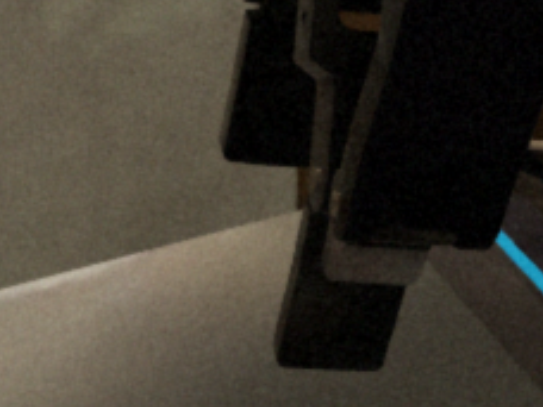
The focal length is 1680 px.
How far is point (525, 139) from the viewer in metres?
0.28

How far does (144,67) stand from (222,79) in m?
0.10

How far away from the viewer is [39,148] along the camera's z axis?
5.684ft

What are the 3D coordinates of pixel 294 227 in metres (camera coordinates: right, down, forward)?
(0.007, 0.007, 0.527)

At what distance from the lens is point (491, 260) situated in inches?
20.38

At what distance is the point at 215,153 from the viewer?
1.86 metres

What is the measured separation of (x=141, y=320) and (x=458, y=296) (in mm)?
94

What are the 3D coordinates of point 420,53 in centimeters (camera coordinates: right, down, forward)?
(2.3, -2.3, 26.4)

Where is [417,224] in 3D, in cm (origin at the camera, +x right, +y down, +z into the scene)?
(2.4, 0.4, 28.5)

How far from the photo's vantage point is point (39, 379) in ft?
1.54

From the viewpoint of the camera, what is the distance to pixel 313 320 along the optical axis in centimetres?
32.5

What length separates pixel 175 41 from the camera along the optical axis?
175.0cm

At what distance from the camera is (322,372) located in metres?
0.47

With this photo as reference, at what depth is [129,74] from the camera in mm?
1743
